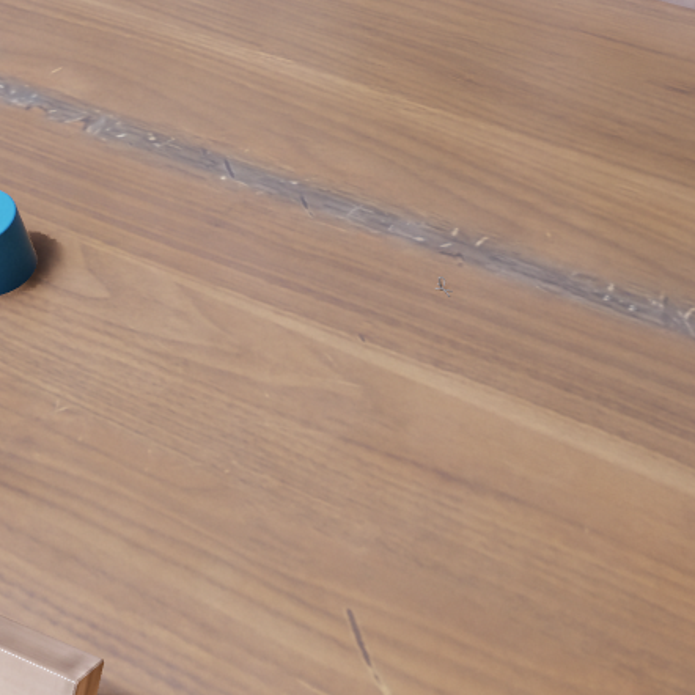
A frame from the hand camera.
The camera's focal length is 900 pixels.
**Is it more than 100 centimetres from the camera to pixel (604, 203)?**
no

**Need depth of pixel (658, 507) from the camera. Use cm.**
34.4 centimetres

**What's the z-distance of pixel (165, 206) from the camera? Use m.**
0.460 metres

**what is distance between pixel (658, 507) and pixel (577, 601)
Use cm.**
5.3 centimetres

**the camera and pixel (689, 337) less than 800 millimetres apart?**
yes

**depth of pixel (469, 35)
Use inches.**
21.7 inches

